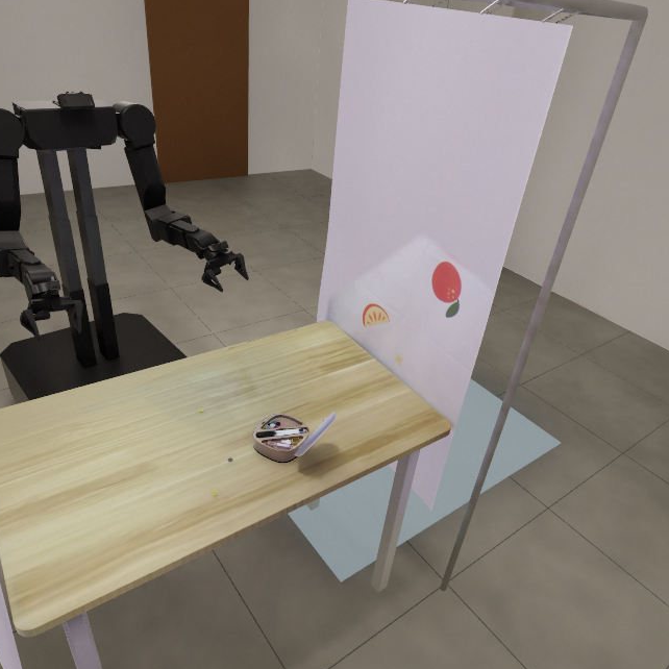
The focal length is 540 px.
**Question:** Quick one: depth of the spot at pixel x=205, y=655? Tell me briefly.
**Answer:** Somewhere near 1.55 metres.

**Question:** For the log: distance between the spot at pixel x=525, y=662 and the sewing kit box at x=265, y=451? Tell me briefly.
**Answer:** Straight line: 1.12 metres.

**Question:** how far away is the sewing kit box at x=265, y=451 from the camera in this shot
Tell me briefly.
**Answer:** 1.22 metres or so.

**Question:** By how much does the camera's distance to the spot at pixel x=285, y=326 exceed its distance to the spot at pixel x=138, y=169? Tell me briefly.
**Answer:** It's 1.25 metres farther away.

